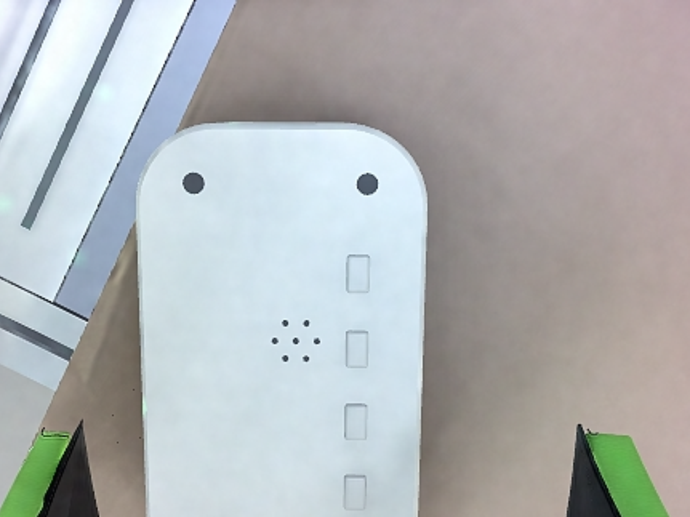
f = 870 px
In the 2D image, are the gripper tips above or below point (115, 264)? below
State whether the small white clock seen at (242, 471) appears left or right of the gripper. left
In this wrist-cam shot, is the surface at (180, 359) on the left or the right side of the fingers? left
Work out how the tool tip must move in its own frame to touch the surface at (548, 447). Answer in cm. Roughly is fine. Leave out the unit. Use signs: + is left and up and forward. [-7, -7, 9]
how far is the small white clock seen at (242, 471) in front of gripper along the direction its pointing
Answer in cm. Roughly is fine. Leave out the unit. 5
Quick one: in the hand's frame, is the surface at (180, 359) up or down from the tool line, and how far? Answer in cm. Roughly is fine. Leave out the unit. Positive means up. -2
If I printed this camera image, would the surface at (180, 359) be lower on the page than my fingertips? no
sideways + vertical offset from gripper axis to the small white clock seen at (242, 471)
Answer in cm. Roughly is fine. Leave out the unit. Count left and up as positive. [2, -5]
